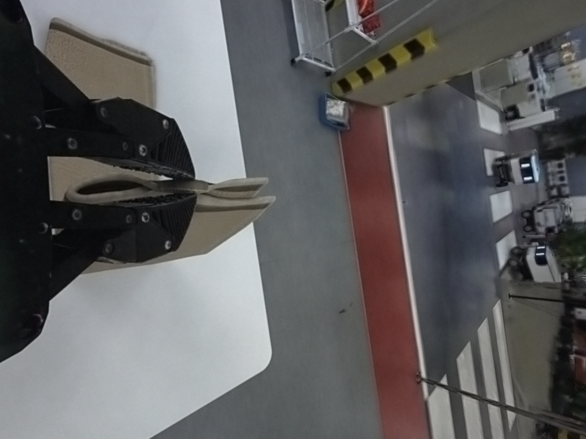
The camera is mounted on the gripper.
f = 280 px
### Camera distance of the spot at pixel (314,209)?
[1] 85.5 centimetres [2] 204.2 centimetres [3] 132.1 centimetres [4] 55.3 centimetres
[2] 204.2 centimetres

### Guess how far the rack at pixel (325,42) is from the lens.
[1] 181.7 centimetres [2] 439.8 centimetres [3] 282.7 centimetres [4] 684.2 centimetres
[1] 181.7 centimetres

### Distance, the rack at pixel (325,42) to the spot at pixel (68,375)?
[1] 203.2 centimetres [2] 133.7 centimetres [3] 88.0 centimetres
[1] 203.2 centimetres

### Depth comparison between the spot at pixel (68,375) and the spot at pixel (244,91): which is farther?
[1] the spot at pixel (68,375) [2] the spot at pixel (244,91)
[2] the spot at pixel (244,91)

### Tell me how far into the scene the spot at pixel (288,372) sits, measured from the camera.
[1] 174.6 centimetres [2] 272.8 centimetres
[1] 174.6 centimetres

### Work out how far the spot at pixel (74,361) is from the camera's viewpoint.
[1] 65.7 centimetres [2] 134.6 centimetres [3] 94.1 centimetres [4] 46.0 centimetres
[4] 46.0 centimetres

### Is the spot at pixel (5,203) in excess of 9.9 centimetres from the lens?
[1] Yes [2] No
[2] No

